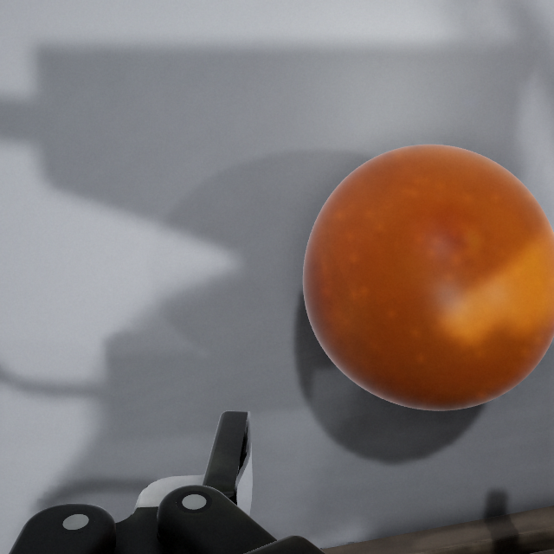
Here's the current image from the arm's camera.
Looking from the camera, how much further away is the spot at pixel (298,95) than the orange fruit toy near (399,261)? 5.4 cm
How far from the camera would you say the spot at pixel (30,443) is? 23.7 cm
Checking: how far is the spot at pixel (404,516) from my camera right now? 23.9 cm
